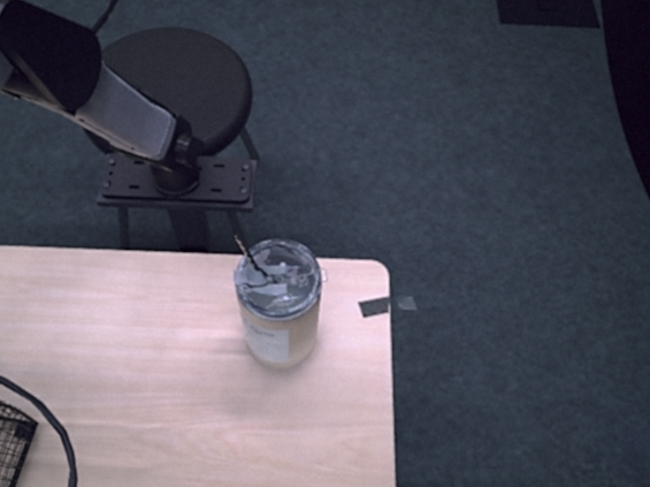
Give me the direct distance from the point at x=159, y=213 to the black wire mesh basket at x=28, y=433.
A) 5.6 feet
B) 3.0 feet
Answer: B) 3.0 feet
The black wire mesh basket at x=28, y=433 is less than 1 foot from camera, true?
A) Yes
B) No
Answer: B) No
Distance of the point at x=574, y=319 relative to the tall tumbler at x=272, y=343?
A) 5.4 feet
B) 3.4 feet
Answer: B) 3.4 feet
For this image, is the camera closer to the tall tumbler at x=272, y=343 or not, when compared with the point at x=337, y=104?
A) No
B) Yes
Answer: B) Yes
